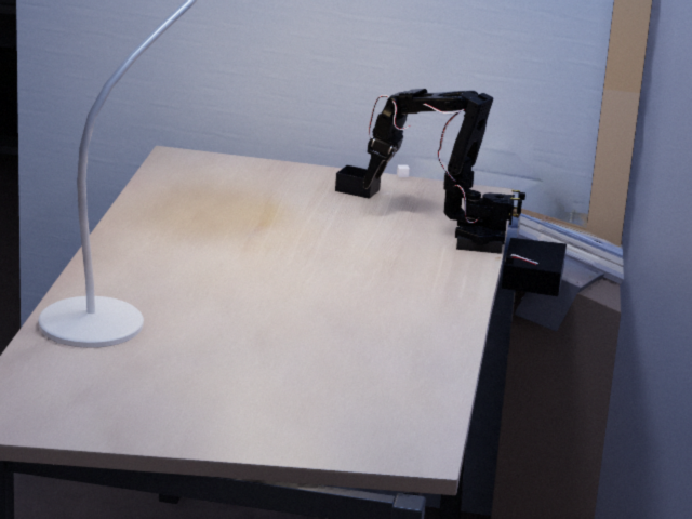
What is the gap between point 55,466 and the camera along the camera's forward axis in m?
2.534

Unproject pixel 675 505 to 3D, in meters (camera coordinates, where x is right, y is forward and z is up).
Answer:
(0.672, 3.767, -0.502)

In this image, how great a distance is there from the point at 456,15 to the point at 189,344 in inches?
38.09

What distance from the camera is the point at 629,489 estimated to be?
3.772 meters

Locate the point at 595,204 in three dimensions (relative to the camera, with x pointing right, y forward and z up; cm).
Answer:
(47.5, 351.4, 10.4)

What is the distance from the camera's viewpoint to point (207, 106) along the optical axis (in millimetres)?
3593

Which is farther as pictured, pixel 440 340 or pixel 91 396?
pixel 440 340

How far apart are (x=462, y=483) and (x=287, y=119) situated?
2.625 feet

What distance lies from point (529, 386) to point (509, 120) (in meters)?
0.509

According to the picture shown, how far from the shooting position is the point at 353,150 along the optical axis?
3.574m

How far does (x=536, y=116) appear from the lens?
3480 mm

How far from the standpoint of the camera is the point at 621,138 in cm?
345.4

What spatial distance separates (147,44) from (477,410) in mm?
1306

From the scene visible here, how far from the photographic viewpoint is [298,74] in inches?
139.10

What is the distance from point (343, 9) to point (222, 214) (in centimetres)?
48.4

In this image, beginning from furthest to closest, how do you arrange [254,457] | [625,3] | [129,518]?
1. [129,518]
2. [625,3]
3. [254,457]

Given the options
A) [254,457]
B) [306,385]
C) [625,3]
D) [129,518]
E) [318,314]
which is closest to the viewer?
[254,457]

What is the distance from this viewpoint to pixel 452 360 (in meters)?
2.802

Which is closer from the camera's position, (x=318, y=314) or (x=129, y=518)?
(x=318, y=314)

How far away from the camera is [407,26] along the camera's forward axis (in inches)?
136.13

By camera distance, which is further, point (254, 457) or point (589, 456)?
point (589, 456)

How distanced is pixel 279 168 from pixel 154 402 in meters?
0.973

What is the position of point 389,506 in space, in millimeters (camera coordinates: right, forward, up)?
(58, 2462, -330)
